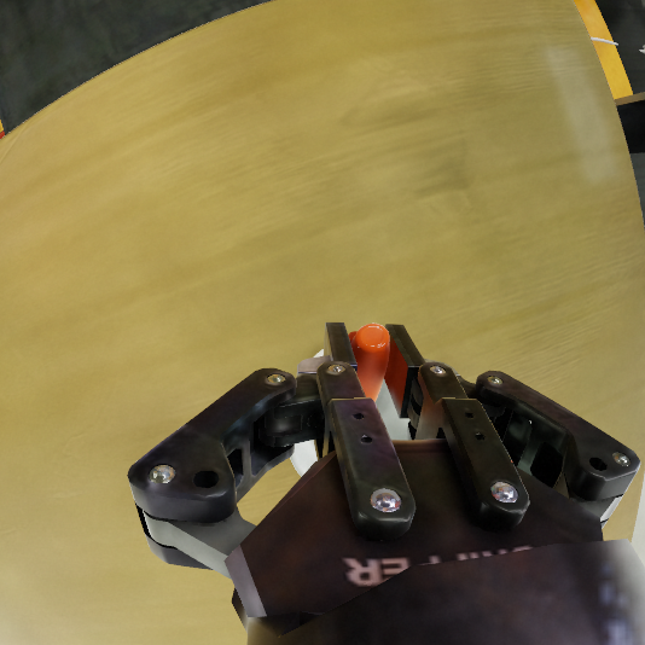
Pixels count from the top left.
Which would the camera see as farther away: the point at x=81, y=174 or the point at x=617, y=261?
The point at x=617, y=261.

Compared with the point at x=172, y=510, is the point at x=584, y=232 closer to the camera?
No.

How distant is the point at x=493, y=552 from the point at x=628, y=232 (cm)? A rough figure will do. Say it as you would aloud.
Thirty-eight centimetres.

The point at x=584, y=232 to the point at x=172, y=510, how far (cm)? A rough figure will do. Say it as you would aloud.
Thirty-seven centimetres.

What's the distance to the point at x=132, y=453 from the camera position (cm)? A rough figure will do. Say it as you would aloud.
Thirty-four centimetres.

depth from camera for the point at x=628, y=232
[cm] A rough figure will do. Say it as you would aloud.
Thirty-two centimetres.

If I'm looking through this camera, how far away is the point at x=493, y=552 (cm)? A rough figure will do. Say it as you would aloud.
Seven centimetres.

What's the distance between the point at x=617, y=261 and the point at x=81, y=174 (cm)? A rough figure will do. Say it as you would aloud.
Forty-six centimetres.

